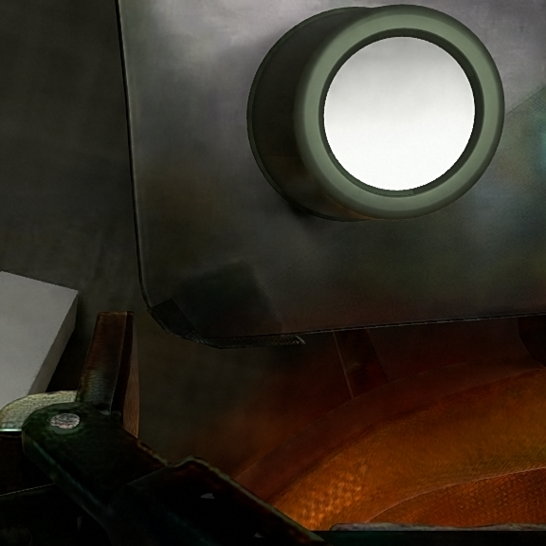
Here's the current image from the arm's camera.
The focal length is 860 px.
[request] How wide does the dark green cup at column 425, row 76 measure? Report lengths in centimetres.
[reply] Approx. 5.2 cm
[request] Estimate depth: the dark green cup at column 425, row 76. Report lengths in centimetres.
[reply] Approx. 21.3 cm
